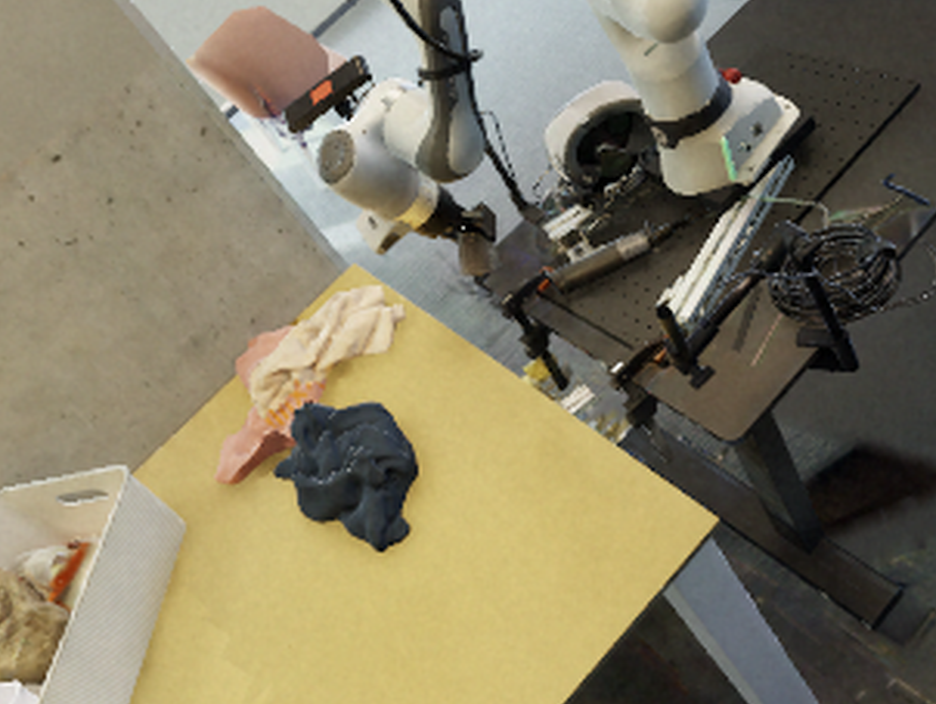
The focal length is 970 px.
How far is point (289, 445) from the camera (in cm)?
156.2
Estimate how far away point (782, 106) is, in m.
1.476
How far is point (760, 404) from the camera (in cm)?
124.5
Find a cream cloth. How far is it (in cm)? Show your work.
Pixel: (357, 311)
Endpoints: (251, 382), (390, 307)
Size in the image = √((390 − 251)² + (382 − 307)²) = 158 px
Real size ≈ 26.1 cm
Distance = focal length × real size / size in the image = 970 × 26.1 / 158 = 160.2 cm
